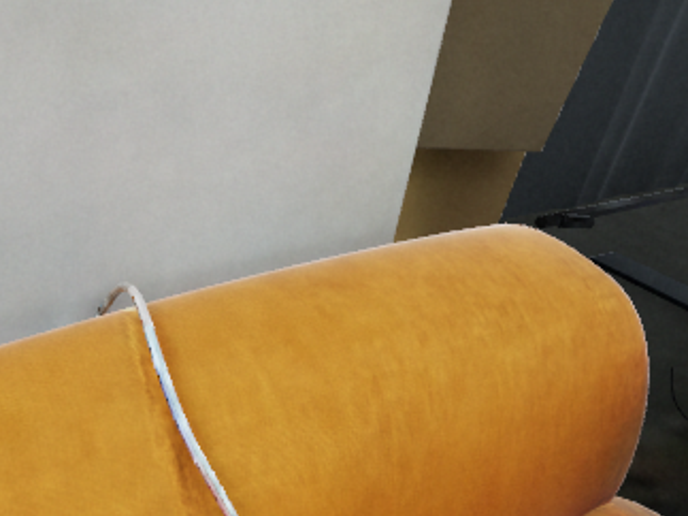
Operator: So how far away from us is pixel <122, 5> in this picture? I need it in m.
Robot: I'd say 0.37 metres.
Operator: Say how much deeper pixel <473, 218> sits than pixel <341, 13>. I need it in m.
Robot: Estimated 1.02 metres.
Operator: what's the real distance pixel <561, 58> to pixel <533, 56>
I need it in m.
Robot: Best guess: 0.07 metres.
